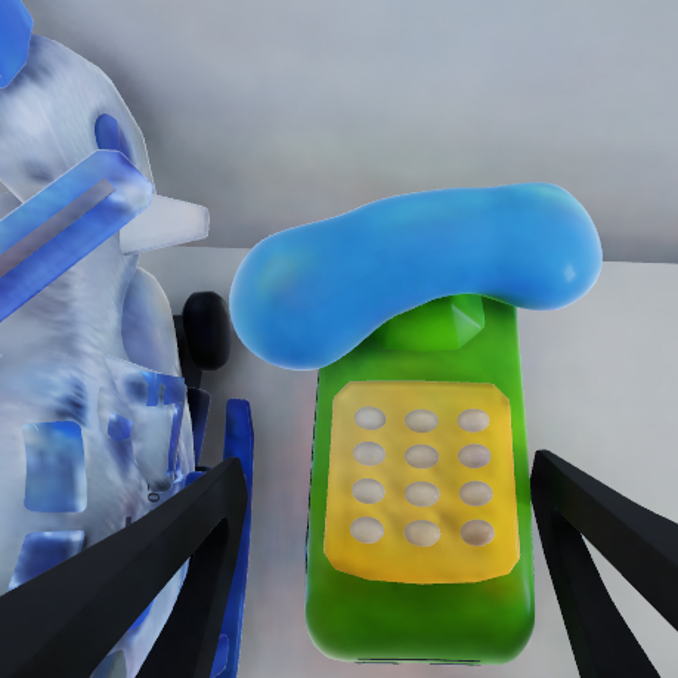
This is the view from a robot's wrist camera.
Checking: how far is the point at (522,517) from my camera right now? Report lengths in millimetres. 89 millimetres
Calculate the distance from the point at (522,517) to the point at (507,468). Report lengths in millimetres. 11 millimetres
please estimate depth for the point at (451,658)
Report lengths in millimetres. 91 millimetres
